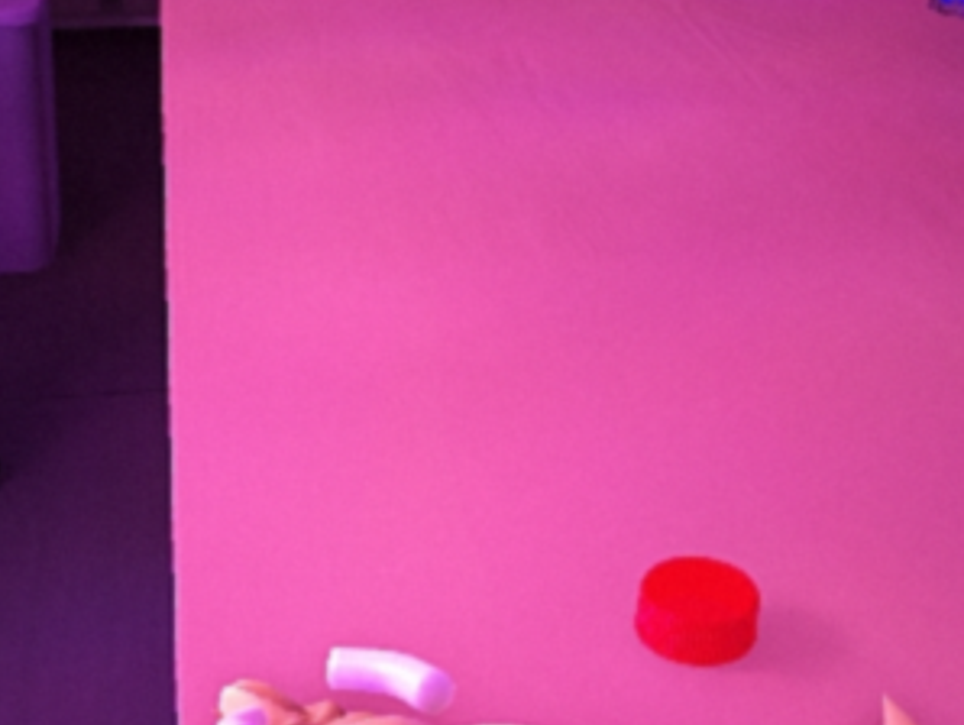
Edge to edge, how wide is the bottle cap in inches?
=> 1.2
